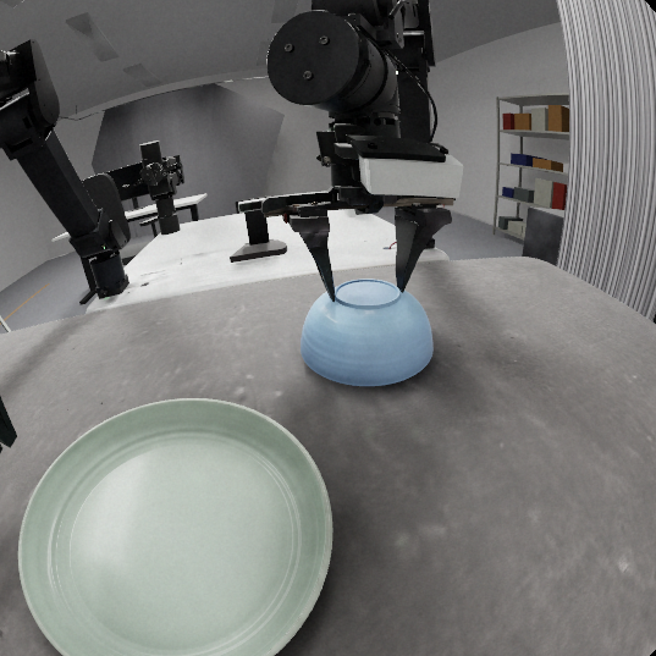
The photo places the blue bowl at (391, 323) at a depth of 10.3 inches.
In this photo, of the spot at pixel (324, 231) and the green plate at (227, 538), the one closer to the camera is the green plate at (227, 538).
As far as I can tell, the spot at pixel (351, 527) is 6.3 inches from the camera.
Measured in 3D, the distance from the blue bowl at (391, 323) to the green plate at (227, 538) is 7.8 inches.
